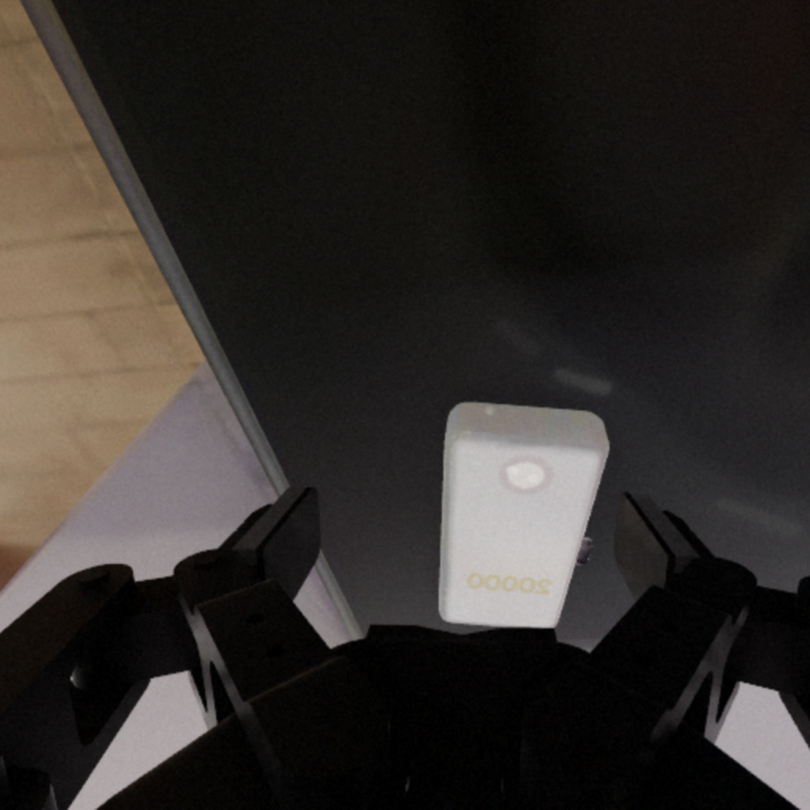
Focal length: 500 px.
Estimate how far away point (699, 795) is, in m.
0.056
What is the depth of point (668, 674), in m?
0.065
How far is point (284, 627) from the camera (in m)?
0.073
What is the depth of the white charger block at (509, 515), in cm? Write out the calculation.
Physical size ≈ 7.1 cm
Edges: (442, 510), (587, 522)
Size in pixels = √((587 − 442)² + (522 − 510)²) = 145 px
Depth = focal length × physical size / size in pixels = 500 × 7.1 / 145 = 24.5 cm
